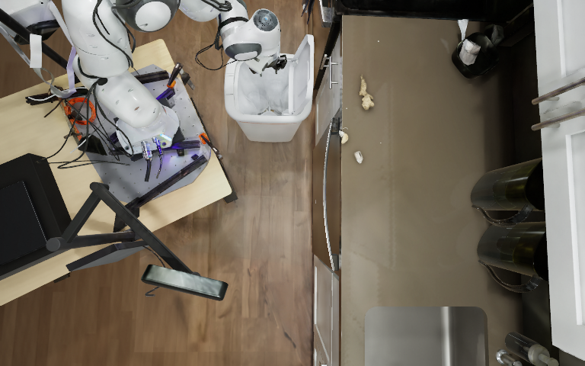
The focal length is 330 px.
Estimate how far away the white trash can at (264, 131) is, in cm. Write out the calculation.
Actual size ≈ 27.9 cm
Endpoints: (243, 131), (296, 131)
Apparent size = 296 − 243 = 53 px
Distance from the camera = focal length × actual size ÷ apparent size = 330 × 27.9 ÷ 53 = 173.7 cm
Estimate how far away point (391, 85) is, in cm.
113.8
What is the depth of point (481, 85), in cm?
115.7
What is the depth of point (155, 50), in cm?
129.7
